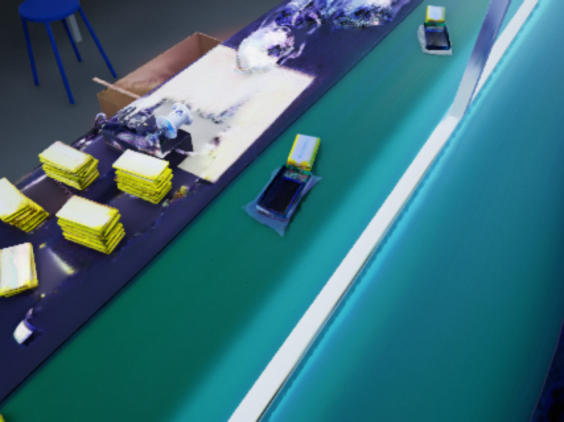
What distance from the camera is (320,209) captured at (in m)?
1.023

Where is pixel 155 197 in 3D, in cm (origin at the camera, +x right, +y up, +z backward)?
(-28.1, 3.1, -99.9)

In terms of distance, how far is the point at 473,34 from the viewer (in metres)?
1.544

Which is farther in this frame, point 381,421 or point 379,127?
point 379,127

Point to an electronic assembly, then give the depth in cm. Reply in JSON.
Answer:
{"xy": [283, 182], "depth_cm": 106.6}

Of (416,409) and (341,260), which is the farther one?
(341,260)

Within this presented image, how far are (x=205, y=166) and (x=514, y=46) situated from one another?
3.596ft

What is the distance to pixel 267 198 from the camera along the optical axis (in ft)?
3.374

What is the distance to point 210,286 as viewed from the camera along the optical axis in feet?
2.901

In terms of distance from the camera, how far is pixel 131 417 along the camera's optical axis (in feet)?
2.369

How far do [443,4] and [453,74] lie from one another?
1.524ft

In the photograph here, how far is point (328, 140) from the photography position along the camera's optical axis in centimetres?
117.8

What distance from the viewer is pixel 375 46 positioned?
1487 mm

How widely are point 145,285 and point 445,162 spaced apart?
756mm

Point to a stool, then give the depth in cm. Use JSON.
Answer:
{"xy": [44, 17], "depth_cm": 222.1}

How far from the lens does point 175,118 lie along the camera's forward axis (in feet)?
3.384

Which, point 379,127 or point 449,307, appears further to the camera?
point 379,127

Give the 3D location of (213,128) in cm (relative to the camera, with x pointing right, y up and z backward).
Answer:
(-18.1, 21.7, -119.3)

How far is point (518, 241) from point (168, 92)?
967 millimetres
